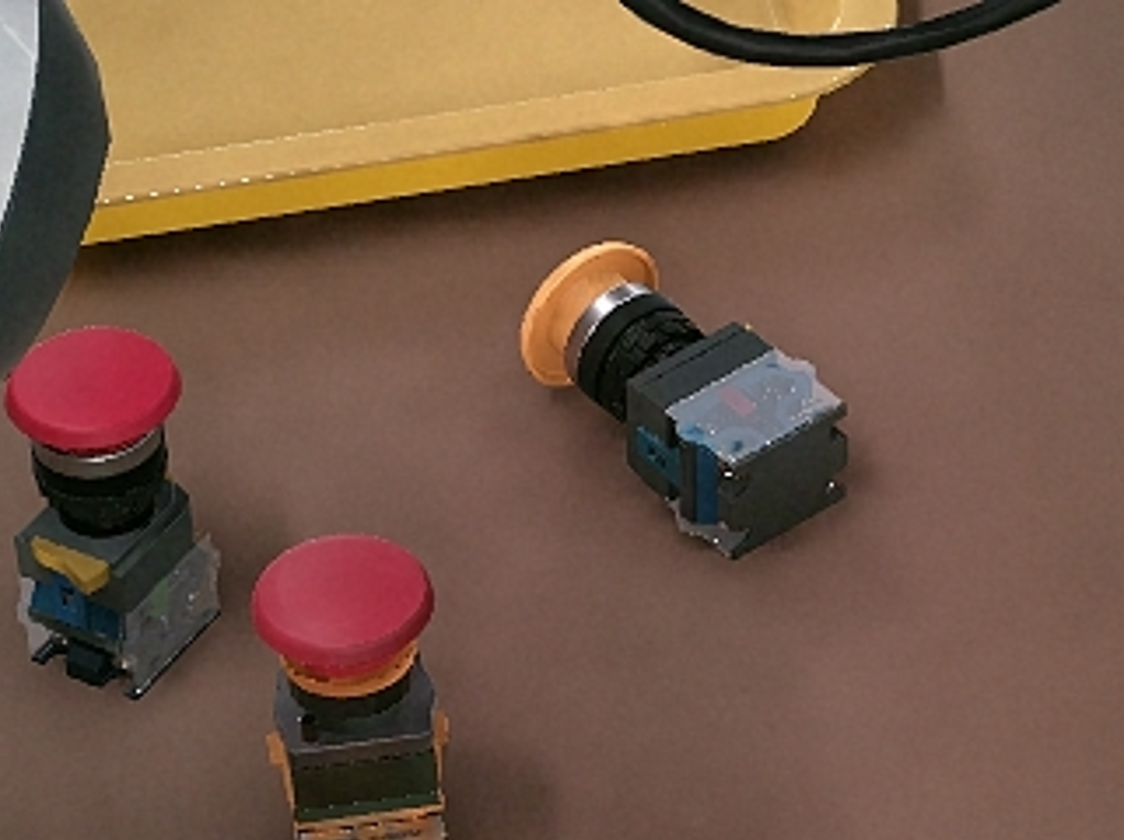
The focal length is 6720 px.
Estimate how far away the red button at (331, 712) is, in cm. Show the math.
Real span ≈ 3.5 cm
Edge pixels: (273, 719), (435, 700)
Span in the image = √((435 − 273)² + (719 − 700)²) = 163 px
Depth = focal length × real span / span in the image = 6720 × 3.5 / 163 = 144.3 cm
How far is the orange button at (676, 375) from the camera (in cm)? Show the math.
Real span ≈ 8.3 cm
Edge pixels: (566, 262), (812, 514)
Span in the image = √((812 − 566)² + (514 − 262)²) = 352 px
Depth = focal length × real span / span in the image = 6720 × 8.3 / 352 = 158.5 cm
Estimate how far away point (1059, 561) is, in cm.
152.9
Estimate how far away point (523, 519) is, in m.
1.55
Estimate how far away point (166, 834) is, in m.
1.48
